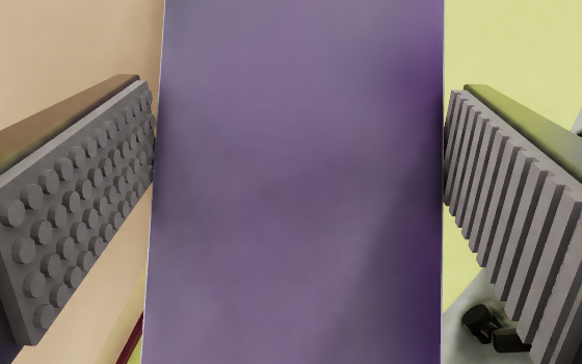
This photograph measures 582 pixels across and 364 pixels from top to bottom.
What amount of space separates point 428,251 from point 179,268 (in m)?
0.05

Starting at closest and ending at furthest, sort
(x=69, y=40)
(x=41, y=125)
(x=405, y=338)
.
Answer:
(x=41, y=125), (x=405, y=338), (x=69, y=40)

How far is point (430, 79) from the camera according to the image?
0.09m

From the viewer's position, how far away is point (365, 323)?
0.09m

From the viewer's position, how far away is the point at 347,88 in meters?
0.09

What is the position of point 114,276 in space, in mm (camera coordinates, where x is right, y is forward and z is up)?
(-58, 145, -31)

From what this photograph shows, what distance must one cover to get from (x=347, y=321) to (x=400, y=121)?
4.3cm

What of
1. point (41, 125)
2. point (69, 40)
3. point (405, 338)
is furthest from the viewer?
point (69, 40)

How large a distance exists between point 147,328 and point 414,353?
5.4 cm

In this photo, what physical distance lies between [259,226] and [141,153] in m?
0.03

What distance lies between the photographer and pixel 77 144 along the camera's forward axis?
66 millimetres

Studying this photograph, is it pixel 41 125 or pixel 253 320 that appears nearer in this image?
pixel 41 125

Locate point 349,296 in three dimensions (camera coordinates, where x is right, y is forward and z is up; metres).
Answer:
(0.012, 0.090, -0.023)

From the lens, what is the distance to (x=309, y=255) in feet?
0.30

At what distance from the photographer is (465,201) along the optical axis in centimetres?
8.2

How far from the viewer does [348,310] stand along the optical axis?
0.293 ft

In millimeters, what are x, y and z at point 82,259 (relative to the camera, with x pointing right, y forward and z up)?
(-31, 66, -12)

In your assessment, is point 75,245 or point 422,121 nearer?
point 75,245

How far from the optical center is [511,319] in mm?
62

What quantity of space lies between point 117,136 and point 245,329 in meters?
0.04

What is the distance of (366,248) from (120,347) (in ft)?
0.45

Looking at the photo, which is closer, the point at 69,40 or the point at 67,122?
the point at 67,122

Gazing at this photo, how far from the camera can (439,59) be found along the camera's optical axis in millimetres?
95
